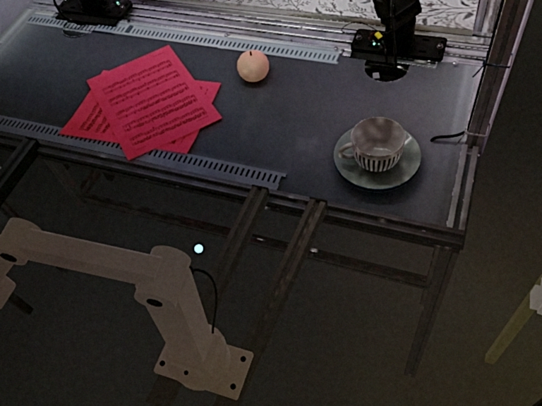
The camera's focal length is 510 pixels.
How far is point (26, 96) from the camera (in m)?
1.197
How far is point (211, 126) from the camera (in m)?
1.068
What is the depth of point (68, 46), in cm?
128.4
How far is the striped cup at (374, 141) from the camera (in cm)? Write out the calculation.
Real size ≈ 9.6 cm
Edge pixels: (351, 131), (401, 154)
Size in the image = √((401 - 351)² + (154 - 131)²) = 55 px
Depth = focal length · real size / size in the image = 510 · 9.6 / 55 = 89.0 cm
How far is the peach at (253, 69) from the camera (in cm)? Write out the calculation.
Real size ≈ 6.6 cm
Edge pixels: (253, 50), (253, 81)
Size in the image = 81 - 50 = 31 px
Depth = focal length · real size / size in the image = 510 · 6.6 / 31 = 108.6 cm
